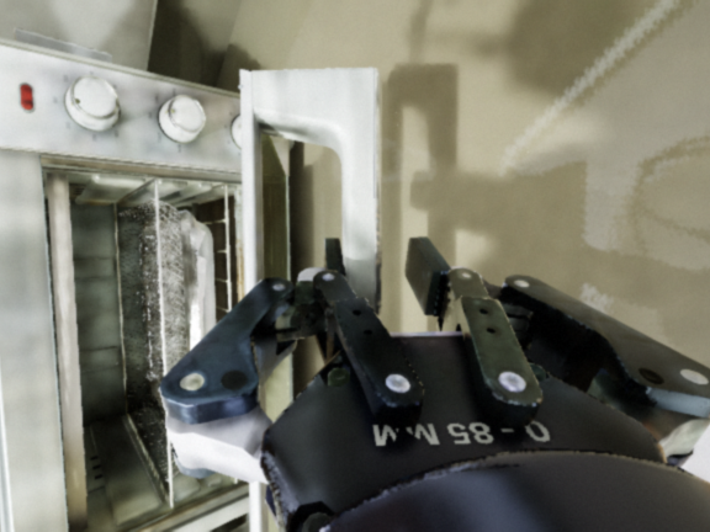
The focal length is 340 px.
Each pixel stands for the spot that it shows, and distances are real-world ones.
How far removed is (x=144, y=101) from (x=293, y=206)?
0.188 metres

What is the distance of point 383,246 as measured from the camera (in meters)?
0.316

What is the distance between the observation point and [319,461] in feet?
0.217

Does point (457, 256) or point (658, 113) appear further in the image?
point (457, 256)

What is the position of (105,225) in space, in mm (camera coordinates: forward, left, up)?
(449, 360, 58)

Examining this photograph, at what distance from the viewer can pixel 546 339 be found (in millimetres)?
119

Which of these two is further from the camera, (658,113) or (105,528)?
(105,528)

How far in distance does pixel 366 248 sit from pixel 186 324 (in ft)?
1.177

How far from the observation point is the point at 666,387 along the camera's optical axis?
0.292 ft

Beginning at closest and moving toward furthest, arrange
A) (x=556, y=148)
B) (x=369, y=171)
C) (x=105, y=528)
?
(x=369, y=171)
(x=556, y=148)
(x=105, y=528)

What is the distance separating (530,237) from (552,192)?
0.094 feet

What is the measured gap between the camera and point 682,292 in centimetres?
18.6

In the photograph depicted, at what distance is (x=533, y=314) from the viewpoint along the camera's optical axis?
13.5cm

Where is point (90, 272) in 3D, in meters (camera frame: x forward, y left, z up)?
(0.435, 0.372, -0.009)

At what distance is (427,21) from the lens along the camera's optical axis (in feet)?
0.892

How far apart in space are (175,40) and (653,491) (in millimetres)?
632

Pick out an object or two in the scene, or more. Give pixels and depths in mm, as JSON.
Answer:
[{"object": "wire mesh basket", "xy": [169, 479], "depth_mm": 307}]

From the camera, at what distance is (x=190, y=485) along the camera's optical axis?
338 millimetres
